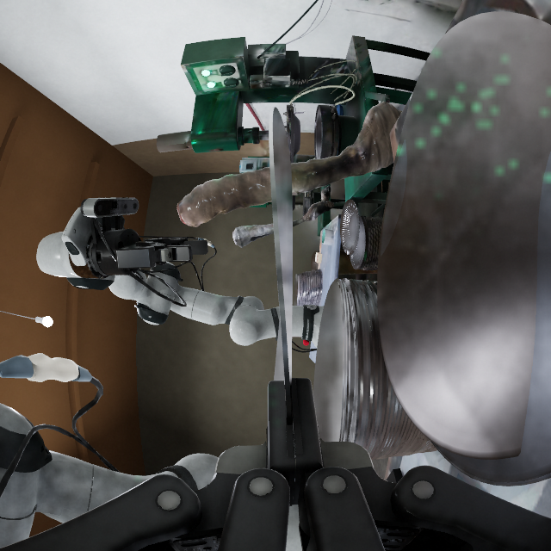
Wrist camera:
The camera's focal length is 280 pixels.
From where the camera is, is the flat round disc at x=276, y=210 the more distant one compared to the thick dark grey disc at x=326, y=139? No
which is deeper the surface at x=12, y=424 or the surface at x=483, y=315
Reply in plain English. The surface at x=12, y=424, by depth.
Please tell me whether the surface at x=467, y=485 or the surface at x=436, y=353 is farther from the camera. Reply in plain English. The surface at x=436, y=353 lies farther out.
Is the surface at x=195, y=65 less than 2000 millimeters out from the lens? Yes
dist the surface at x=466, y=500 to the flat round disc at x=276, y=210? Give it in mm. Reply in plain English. The distance is about 81 millimeters.
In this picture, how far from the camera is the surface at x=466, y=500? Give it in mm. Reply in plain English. Close to 33 millimeters.
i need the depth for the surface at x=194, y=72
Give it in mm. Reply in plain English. It's roughly 749 millimeters from the lens.
